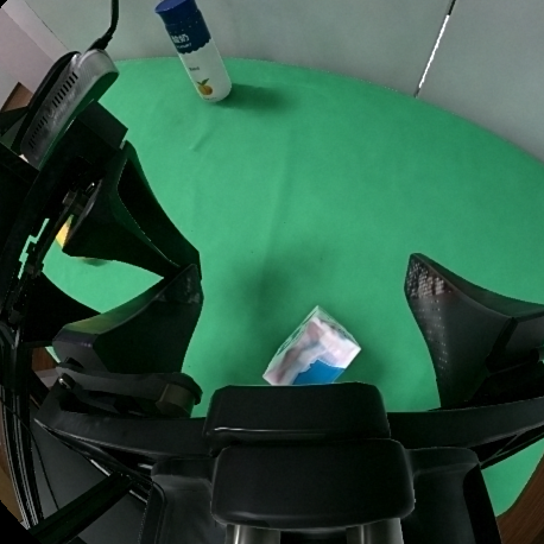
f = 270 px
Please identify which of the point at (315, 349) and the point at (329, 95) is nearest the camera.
The point at (315, 349) is closest.
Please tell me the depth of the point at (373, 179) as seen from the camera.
That's 0.284 m.
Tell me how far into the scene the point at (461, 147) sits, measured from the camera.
The camera is 0.268 m from the point at (461, 147).
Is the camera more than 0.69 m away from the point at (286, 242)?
no
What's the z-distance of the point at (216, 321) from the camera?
Around 0.296 m.
